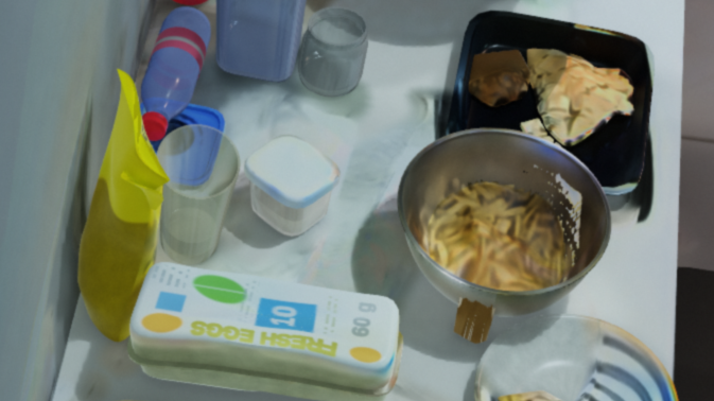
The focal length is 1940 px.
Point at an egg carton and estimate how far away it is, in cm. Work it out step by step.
Location: (209, 334)
Edge pixels: (131, 315), (401, 357)
Size in pixels = sqrt((401 - 131)^2 + (357 - 315)^2) = 273 px
Physical size ≈ 25.5 cm
Depth = focal length * physical size / size in pixels = 1940 * 25.5 / 273 = 181.2 cm
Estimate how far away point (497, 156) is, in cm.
201.7
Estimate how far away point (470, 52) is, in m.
2.149
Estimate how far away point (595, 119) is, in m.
2.113
